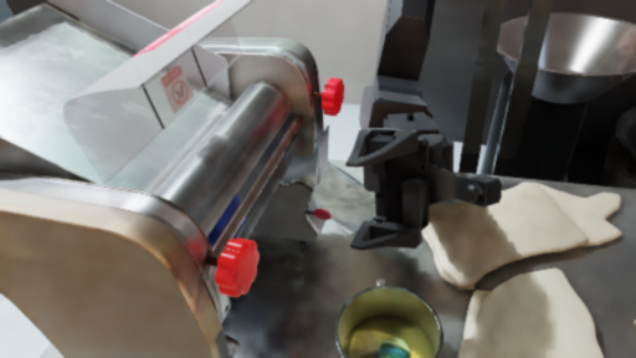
For this image, is the surface at (x=349, y=357) less than 30 cm away from the camera?
=> No.
What distance separates the steel cup at (x=417, y=325) from the camera?
=> Somewhere near 58.8 cm.
Need depth of the pale dough sheet at (x=468, y=247) from the camera.
=> Maybe 67.3 cm.
How much distance separates the camera from the surface at (x=313, y=335)?
=> 61.0 cm, roughly.
Which one is farther, camera-wise: the surface at (x=449, y=308) or the surface at (x=558, y=113)?
=> I'd go with the surface at (x=558, y=113).
How far does the surface at (x=449, y=308) sit from the steel cup at (x=417, y=325)?
=> About 6.4 cm apart.
depth of the surface at (x=257, y=331)
=> About 62.4 cm from the camera.
